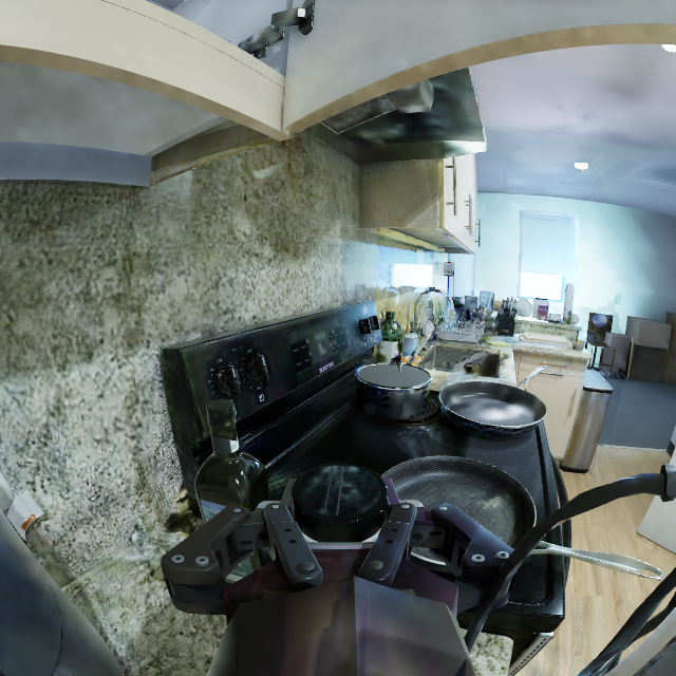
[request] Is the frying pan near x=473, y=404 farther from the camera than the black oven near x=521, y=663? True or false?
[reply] True.
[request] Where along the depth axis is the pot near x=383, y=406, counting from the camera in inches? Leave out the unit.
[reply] 32.6
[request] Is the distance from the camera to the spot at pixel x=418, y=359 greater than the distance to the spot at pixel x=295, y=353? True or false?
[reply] True.
